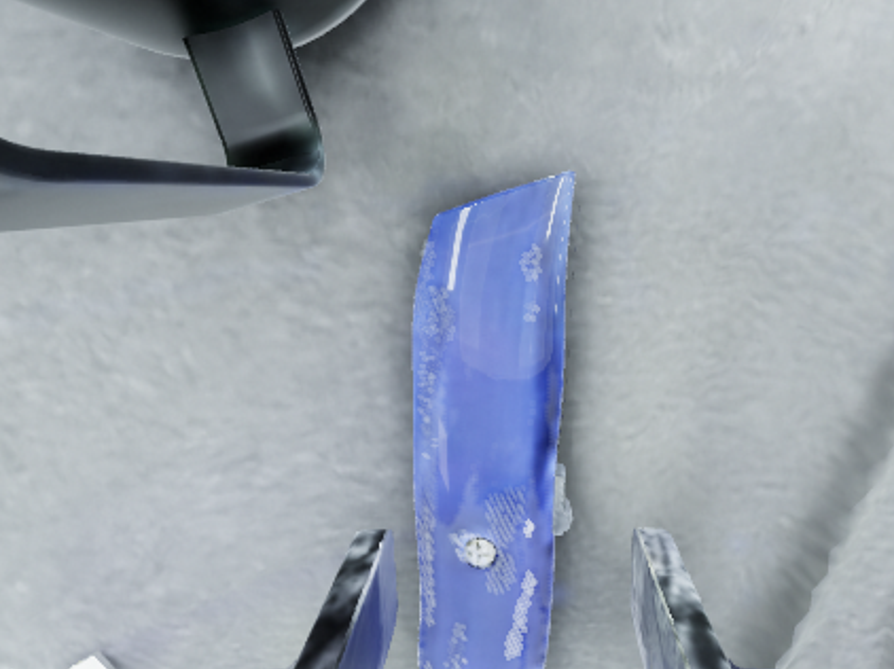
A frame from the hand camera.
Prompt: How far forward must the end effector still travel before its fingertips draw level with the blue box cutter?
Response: 1cm

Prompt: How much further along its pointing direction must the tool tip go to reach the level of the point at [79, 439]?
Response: 2cm

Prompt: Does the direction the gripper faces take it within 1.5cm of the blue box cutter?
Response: Nope

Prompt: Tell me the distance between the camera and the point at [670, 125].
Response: 11cm

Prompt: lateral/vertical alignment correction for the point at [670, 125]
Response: Right by 3cm, up by 9cm

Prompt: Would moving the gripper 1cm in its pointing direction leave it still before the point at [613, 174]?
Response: Yep

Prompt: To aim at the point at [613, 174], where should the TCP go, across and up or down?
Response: Right by 2cm, up by 8cm

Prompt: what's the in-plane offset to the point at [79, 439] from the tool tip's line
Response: Left by 10cm, up by 2cm

